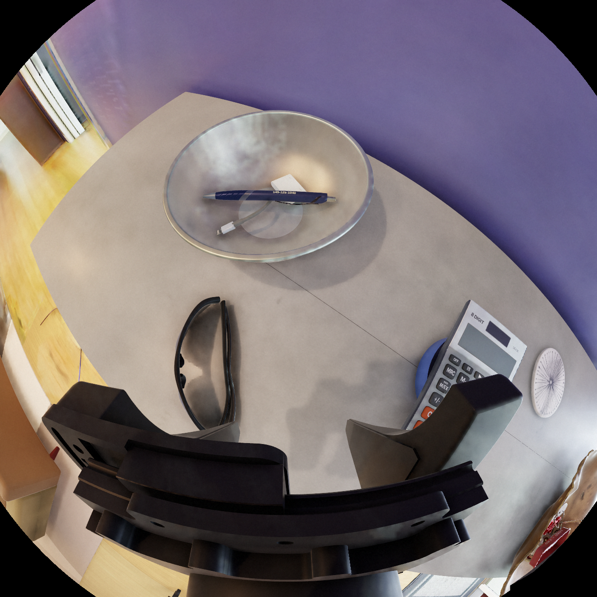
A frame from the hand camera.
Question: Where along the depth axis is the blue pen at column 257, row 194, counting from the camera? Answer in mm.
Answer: 240 mm

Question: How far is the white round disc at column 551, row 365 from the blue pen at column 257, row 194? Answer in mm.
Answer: 465 mm

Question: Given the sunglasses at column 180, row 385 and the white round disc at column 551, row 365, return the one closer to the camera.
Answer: The sunglasses

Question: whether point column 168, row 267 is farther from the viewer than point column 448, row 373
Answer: Yep

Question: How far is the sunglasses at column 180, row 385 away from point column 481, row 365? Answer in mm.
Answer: 273 mm

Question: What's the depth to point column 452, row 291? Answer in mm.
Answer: 253 mm

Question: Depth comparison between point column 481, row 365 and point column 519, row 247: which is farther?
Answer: Point column 519, row 247

